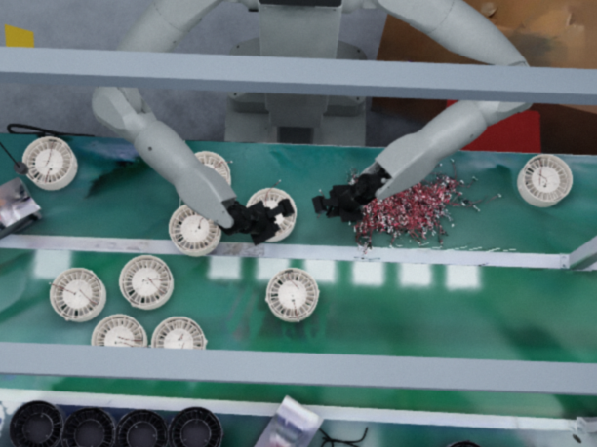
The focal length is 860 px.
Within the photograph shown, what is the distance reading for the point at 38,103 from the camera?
10.881 ft

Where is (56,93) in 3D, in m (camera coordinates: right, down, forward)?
(-0.943, -0.505, 3.328)

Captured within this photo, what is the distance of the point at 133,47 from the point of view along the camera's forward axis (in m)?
2.070

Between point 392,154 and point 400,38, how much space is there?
932 mm

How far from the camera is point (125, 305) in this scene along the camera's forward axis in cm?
237.5

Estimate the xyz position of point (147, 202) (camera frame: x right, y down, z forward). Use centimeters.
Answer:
(-43.0, -6.1, 244.4)

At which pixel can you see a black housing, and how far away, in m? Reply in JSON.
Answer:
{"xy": [35, 429], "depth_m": 2.255}

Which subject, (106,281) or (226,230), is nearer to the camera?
(226,230)

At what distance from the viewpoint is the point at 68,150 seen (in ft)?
8.035

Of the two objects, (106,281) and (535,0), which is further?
(535,0)

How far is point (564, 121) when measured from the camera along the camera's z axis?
2.988 metres

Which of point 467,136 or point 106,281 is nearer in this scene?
point 467,136

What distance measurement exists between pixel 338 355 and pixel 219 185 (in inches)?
40.71

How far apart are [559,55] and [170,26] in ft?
4.918

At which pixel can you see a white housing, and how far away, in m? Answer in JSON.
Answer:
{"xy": [153, 279], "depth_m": 2.345}

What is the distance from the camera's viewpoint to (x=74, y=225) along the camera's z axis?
7.952 ft

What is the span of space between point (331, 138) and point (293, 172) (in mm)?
604

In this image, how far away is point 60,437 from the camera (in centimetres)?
221.2

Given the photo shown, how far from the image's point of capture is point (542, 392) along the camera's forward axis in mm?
1162
